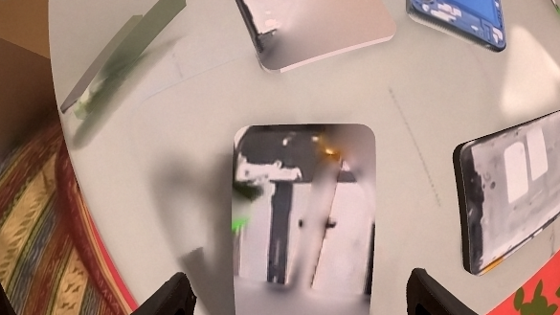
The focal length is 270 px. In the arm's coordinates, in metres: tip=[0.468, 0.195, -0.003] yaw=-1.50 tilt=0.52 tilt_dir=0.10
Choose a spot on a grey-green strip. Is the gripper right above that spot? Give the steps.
Grey-green strip: pixel (106, 78)
Spot straight below the gripper: (300, 260)
Error right in the image ≈ -0.114 m
Error up in the image ≈ 0.104 m
Image right, in the arm's axes = (cos(yaw), sin(yaw)) = (cos(-1.50), sin(-1.50)) = (0.071, -0.997)
Image up, in the arm's axes = (-sin(yaw), cos(yaw)) = (0.997, 0.071)
Move = error right · image right + error up · image up = -0.114 · (0.071, -0.997) + 0.104 · (0.997, 0.071) = (0.096, 0.121) m
New position = tip + move = (0.468, 0.195) + (0.096, 0.121) = (0.564, 0.316) m
Length of the move = √(0.096² + 0.121²) = 0.154 m
Lined up (within 0.02 m)? 0.154 ≥ 0.02, so no
